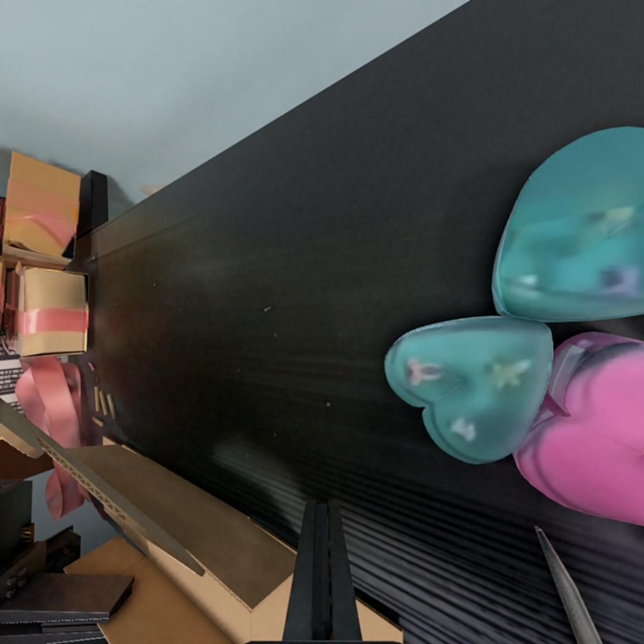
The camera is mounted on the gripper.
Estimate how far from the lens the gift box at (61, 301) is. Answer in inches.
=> roughly 9.9 in
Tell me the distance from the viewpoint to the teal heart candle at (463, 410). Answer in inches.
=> roughly 2.7 in
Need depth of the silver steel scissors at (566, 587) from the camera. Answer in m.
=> roughly 0.071 m
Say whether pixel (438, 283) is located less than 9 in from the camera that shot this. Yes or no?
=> yes
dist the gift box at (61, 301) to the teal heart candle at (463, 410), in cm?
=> roughly 36.0 cm
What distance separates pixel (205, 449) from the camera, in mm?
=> roughly 170 mm
